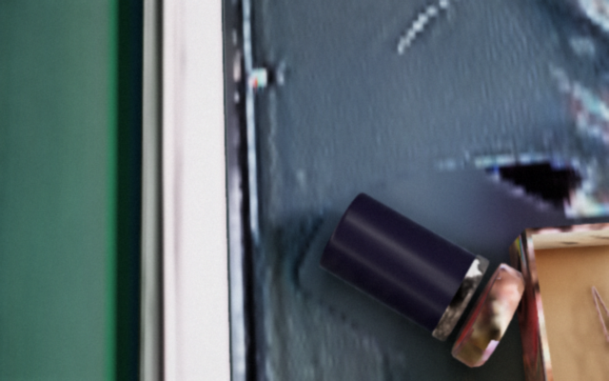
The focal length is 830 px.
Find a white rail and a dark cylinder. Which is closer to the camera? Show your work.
White rail: at (198, 194), depth ≈ 62.5 cm
Dark cylinder: at (403, 252), depth ≈ 54.6 cm
Depths: 54.6 < 62.5
Closer to the camera: dark cylinder
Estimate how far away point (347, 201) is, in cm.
62.2
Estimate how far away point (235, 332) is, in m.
0.601
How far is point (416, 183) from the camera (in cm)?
62.2
